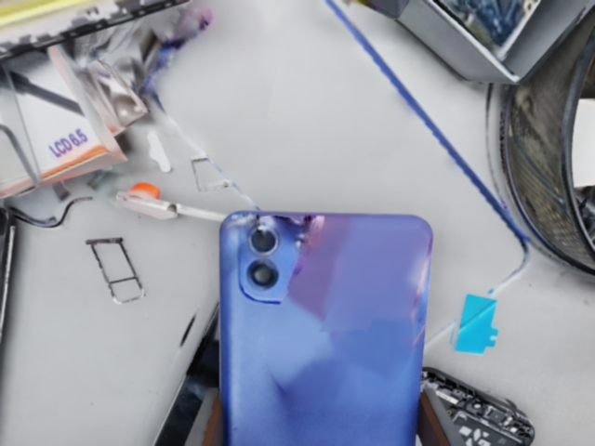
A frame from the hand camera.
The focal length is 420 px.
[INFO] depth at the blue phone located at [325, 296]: 14.7 centimeters
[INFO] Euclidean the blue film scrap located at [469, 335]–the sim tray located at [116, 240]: 16.8 centimeters
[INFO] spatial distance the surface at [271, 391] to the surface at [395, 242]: 7.1 centimeters
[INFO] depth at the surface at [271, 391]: 15.3 centimeters
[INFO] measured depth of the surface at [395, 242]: 14.4 centimeters
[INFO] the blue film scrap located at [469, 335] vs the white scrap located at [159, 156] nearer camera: the white scrap
